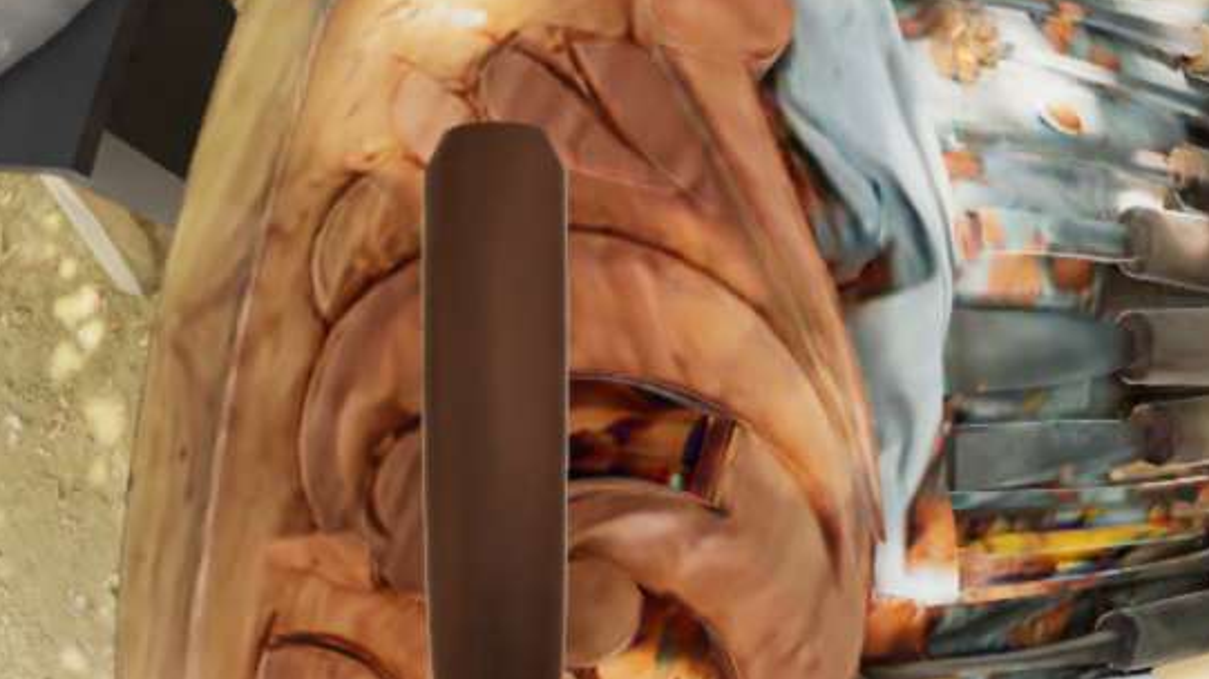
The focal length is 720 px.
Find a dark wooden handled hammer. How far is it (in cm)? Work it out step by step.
Location: (474, 581)
Edges: (426, 587), (567, 587)
Size in pixels = 567 − 426 = 141 px
Actual size ≈ 2.4 cm
Distance from the camera = focal length × actual size ÷ size in pixels = 720 × 2.4 ÷ 141 = 12.3 cm
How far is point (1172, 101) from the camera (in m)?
0.184
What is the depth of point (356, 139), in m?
0.169
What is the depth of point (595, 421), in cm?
19.5
